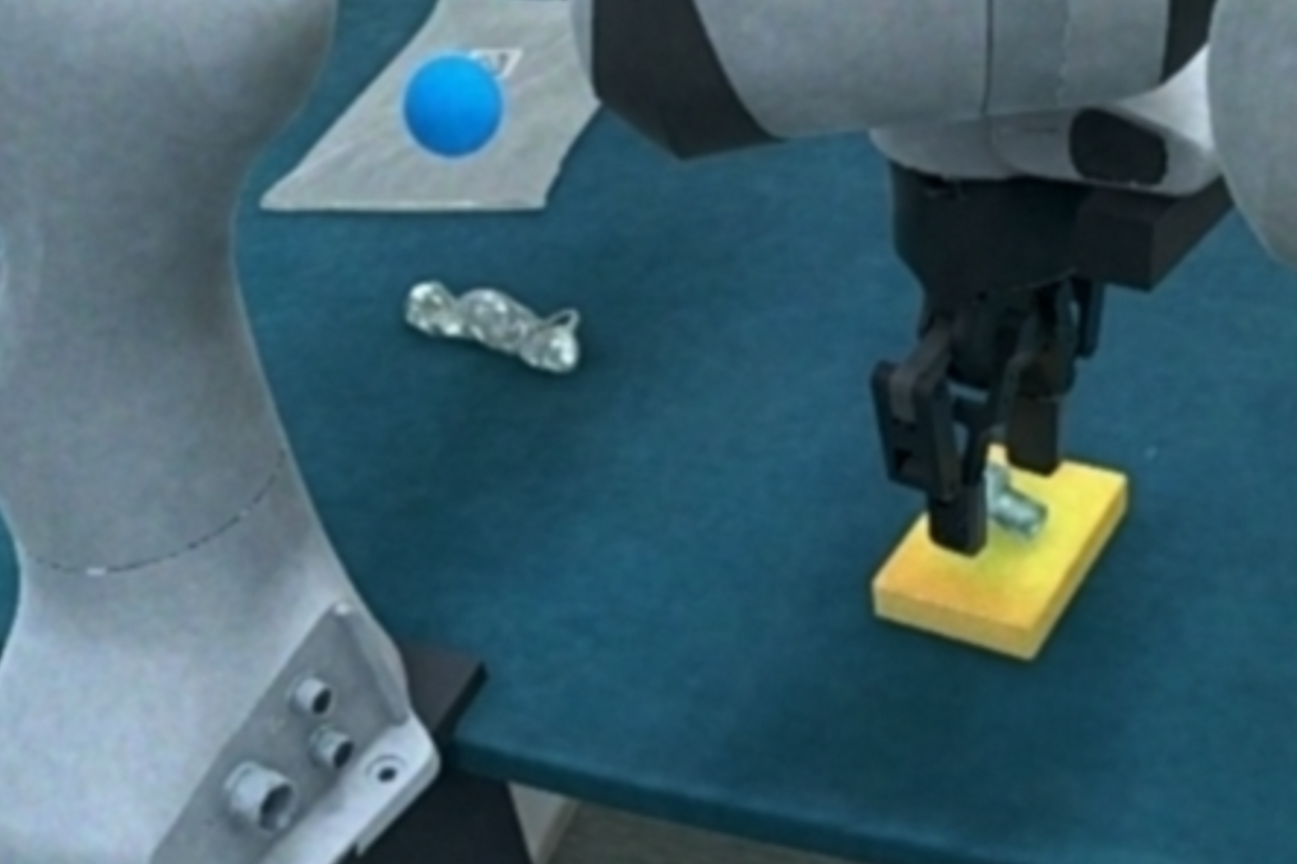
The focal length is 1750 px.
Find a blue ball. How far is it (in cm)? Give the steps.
Pixel: (464, 118)
Opposite edges: (416, 143), (488, 70)
Span in pixels = √((488 − 416)² + (143 − 70)²) = 103 px
Real span ≈ 6.2 cm
Depth = focal length × real span / span in pixels = 1750 × 6.2 / 103 = 105.3 cm
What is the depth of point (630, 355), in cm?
91.0
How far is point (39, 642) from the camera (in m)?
0.663
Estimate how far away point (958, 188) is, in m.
0.597
